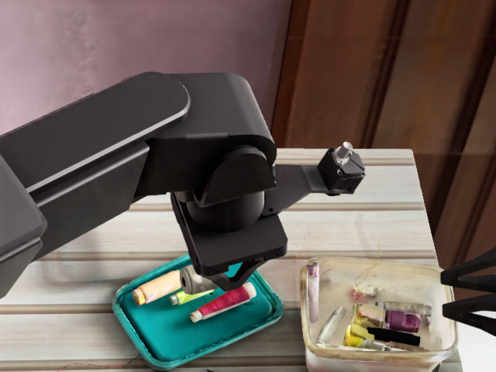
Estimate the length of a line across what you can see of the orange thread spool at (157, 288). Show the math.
Real span ≈ 1.6 cm
Edge pixels: (154, 279), (161, 296)
Span in pixels = √((161 - 154)² + (296 - 279)²) = 18 px
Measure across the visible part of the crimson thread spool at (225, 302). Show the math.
Real span ≈ 6.1 cm
Edge pixels: (191, 319), (254, 288)
Span in pixels = √((254 - 191)² + (319 - 288)²) = 70 px
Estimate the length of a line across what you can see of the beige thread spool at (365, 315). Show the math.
Real span ≈ 2.9 cm
Edge pixels: (351, 313), (384, 319)
Span in pixels = √((384 - 351)² + (319 - 313)²) = 34 px
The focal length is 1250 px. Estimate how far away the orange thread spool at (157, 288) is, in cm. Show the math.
Distance = focal length × real span / span in pixels = 1250 × 1.6 / 18 = 111.1 cm
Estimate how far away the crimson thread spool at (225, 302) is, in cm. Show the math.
Distance = focal length × real span / span in pixels = 1250 × 6.1 / 70 = 108.9 cm
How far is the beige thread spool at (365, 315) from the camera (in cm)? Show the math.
Distance = focal length × real span / span in pixels = 1250 × 2.9 / 34 = 106.6 cm
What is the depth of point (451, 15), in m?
1.498
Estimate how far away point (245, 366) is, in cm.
105.6
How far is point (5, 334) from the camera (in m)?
1.053
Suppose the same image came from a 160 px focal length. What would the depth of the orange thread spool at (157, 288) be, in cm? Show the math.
Distance = focal length × real span / span in pixels = 160 × 1.6 / 18 = 14.2 cm
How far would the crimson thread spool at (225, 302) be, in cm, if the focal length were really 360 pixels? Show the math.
Distance = focal length × real span / span in pixels = 360 × 6.1 / 70 = 31.4 cm
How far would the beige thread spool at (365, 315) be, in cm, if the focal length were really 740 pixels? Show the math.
Distance = focal length × real span / span in pixels = 740 × 2.9 / 34 = 63.1 cm
